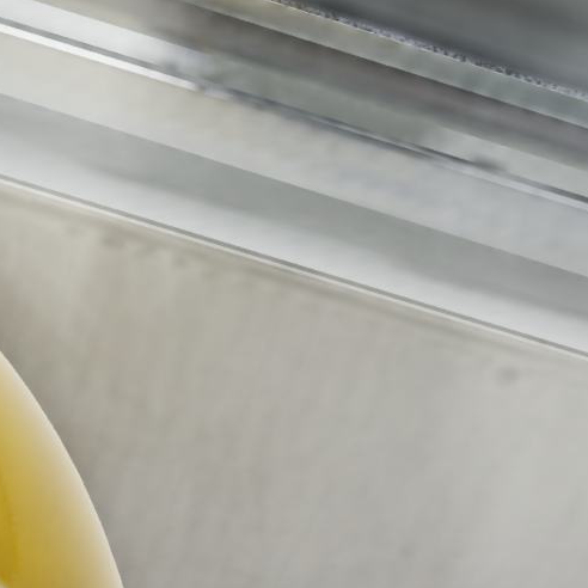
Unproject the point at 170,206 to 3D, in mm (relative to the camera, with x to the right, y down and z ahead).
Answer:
(-13, -9, 117)

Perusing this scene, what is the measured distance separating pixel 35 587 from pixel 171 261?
4.9 centimetres

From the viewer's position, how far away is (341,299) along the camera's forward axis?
0.384ft

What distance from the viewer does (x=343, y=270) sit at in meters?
0.118

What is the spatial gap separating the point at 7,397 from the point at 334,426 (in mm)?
49

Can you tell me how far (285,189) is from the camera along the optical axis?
0.128m

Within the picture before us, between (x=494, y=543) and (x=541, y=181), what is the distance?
4.3 cm

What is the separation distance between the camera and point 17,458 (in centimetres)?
7.9

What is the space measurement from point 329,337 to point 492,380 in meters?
0.018

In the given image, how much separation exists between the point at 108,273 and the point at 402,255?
0.032 metres

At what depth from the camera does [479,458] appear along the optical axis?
0.421 ft

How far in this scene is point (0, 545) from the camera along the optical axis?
0.070 meters

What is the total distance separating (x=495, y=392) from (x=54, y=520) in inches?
2.33

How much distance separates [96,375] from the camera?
0.123 metres

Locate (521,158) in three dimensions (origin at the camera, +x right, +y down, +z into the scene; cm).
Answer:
(2.7, -1.6, 13.7)

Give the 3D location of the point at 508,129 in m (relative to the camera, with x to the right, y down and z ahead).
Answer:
(0.025, -0.019, 0.136)

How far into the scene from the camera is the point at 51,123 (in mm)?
123

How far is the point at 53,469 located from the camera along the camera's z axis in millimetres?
85
